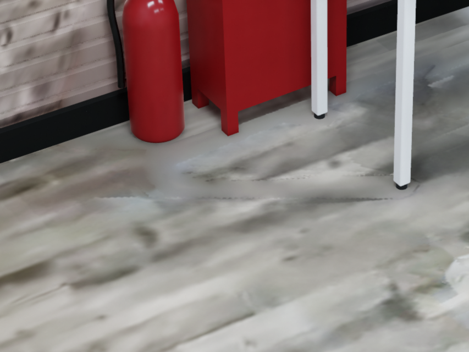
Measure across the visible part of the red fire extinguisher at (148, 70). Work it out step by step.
Actual size ≈ 13.1 cm
Edges: (125, 72), (181, 69)
Size in pixels = √((181 − 125)² + (72 − 69)²) = 56 px
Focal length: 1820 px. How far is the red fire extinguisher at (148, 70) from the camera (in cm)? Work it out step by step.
Depth = focal length × actual size / size in pixels = 1820 × 13.1 / 56 = 425.8 cm
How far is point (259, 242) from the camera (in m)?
4.016
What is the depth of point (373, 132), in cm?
435.2
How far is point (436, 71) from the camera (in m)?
4.561
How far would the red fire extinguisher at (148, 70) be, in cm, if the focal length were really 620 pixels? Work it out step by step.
Depth = focal length × actual size / size in pixels = 620 × 13.1 / 56 = 145.0 cm
